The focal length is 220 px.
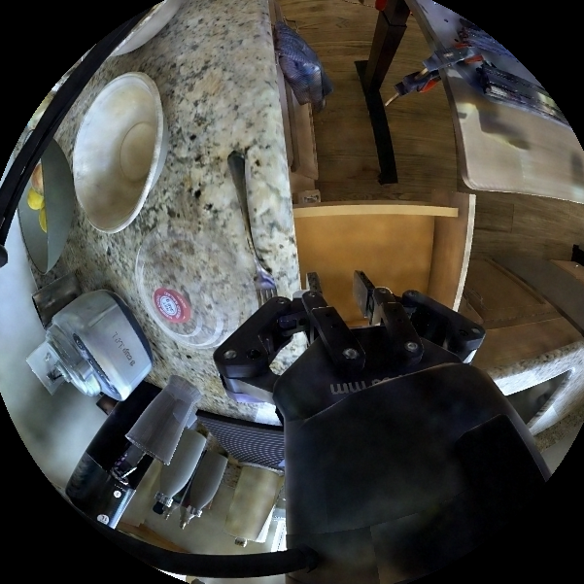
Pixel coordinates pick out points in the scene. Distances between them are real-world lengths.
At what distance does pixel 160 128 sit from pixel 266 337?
0.207m

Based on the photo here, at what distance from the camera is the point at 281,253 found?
23.6 cm

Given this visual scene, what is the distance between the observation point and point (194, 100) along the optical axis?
0.164 meters

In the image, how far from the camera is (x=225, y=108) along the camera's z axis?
168 millimetres

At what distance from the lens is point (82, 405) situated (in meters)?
0.376

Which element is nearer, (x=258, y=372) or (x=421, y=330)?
(x=258, y=372)

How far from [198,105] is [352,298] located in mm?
415

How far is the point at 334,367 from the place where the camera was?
78mm

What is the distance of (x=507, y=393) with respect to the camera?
277 millimetres

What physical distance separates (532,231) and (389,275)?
1503mm

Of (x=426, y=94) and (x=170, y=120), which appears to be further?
(x=426, y=94)

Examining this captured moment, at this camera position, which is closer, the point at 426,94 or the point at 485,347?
the point at 485,347

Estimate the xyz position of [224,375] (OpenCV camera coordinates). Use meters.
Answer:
(-0.028, 0.035, 0.083)

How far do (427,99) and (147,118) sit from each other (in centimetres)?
124.5

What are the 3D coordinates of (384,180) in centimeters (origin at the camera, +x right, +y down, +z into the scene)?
(42.6, -51.7, 85.4)

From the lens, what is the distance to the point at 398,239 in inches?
13.99

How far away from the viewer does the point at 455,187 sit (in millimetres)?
828

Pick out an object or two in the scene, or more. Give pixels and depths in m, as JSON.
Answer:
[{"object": "clear plastic lid", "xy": [203, 284], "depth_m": 0.239}, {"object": "blue gray towel", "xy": [303, 73], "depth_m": 0.246}, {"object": "bottle", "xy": [202, 481], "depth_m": 0.455}, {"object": "translucent gray container", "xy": [180, 400], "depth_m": 0.366}, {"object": "white bowl", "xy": [110, 168], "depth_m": 0.211}]
